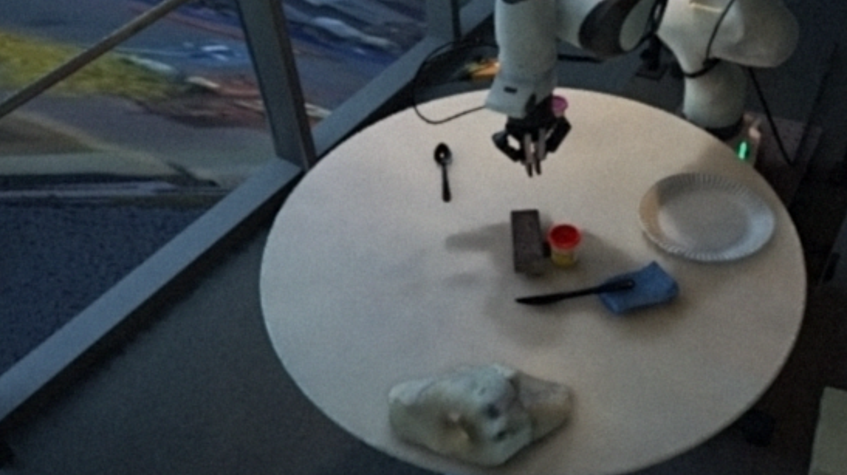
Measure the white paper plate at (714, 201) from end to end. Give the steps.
Actual size ≈ 22.3 cm
Edges: (637, 217), (775, 217)
Size in pixels = 775 - 637 = 138 px
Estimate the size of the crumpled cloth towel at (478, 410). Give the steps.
Actual size ≈ 22.3 cm
Edges: (398, 384), (546, 433)
Size in pixels = sqrt((546 - 398)^2 + (433 - 384)^2) = 156 px
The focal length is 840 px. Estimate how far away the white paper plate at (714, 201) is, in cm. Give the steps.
Depth = focal length * actual size / size in pixels = 840 * 22.3 / 138 = 135.7 cm
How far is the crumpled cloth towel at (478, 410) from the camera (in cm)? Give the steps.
Depth = focal length * actual size / size in pixels = 840 * 22.3 / 156 = 120.1 cm
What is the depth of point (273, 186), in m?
3.261
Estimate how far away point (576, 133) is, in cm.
166.4
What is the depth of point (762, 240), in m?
1.375
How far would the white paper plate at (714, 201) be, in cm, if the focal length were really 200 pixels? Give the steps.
Depth = focal length * actual size / size in pixels = 200 * 22.3 / 138 = 32.3 cm
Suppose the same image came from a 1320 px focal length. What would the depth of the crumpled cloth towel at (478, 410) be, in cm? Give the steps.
Depth = focal length * actual size / size in pixels = 1320 * 22.3 / 156 = 188.7 cm
